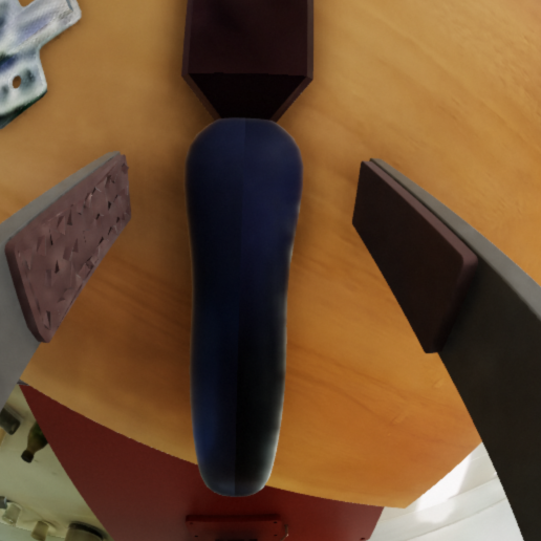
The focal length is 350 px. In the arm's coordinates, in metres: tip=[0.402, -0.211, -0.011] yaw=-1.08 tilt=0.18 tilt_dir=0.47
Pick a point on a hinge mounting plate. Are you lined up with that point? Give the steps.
Hinge mounting plate: pixel (39, 22)
Going straight down, the gripper lands at: (244, 179)
Error right in the image ≈ -0.072 m
Error up in the image ≈ 0.058 m
Image right, in the arm's axes = (cos(yaw), sin(yaw)) = (cos(-1.08), sin(-1.08)) = (0.471, -0.882)
Image up, in the arm's axes = (-sin(yaw), cos(yaw)) = (0.882, 0.471)
Move = error right * image right + error up * image up = -0.072 * (0.471, -0.882) + 0.058 * (0.882, 0.471) = (0.017, 0.091) m
Target = tip + move = (0.402, -0.211) + (0.017, 0.091) = (0.419, -0.120) m
Distance to move = sqrt(0.017^2 + 0.091^2) = 0.093 m
Lined up (within 0.02 m)? 0.093 >= 0.02, so no
